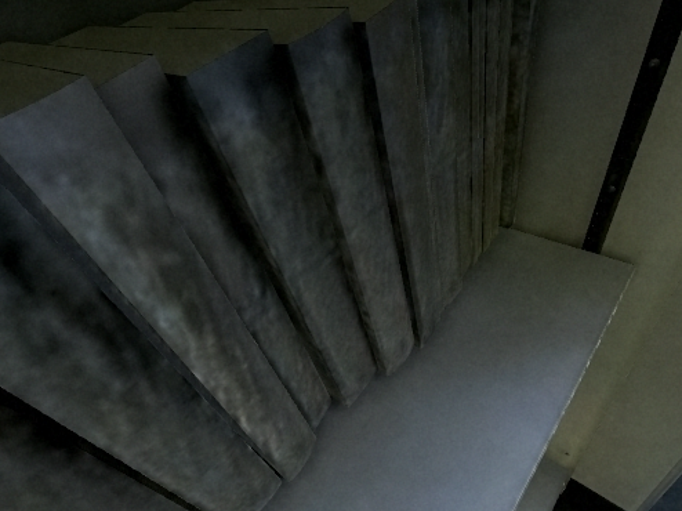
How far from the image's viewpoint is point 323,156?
6.85 inches

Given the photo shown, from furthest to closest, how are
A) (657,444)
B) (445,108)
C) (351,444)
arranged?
(657,444) → (351,444) → (445,108)

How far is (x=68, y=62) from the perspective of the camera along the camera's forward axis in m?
0.150

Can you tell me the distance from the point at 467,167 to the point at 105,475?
11.36 inches

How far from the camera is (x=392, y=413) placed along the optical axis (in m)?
0.282

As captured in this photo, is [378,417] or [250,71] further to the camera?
[378,417]

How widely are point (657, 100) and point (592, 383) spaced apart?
12.95 inches

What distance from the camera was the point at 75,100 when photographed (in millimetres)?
106

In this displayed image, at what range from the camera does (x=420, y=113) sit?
0.709 ft

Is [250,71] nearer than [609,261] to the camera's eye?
Yes

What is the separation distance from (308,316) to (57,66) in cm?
14.8

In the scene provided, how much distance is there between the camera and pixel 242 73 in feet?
0.463

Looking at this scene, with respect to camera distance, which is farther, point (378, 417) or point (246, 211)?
point (378, 417)

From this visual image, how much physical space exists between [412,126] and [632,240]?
0.287 metres

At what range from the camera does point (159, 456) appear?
166mm

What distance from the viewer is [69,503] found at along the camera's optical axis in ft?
0.483

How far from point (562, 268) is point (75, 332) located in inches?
15.18

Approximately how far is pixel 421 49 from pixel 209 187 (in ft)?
0.416

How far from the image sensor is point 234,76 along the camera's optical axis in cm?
13.9

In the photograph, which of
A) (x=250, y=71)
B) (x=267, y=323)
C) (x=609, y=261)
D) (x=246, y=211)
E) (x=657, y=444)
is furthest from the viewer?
(x=657, y=444)

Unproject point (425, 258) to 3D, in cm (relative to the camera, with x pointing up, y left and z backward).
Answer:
(-0.3, -5.8, -27.1)

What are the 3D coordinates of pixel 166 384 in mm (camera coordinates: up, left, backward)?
(-51, 68, -155)

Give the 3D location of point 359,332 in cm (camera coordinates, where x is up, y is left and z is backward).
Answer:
(-5.1, -1.2, -26.3)
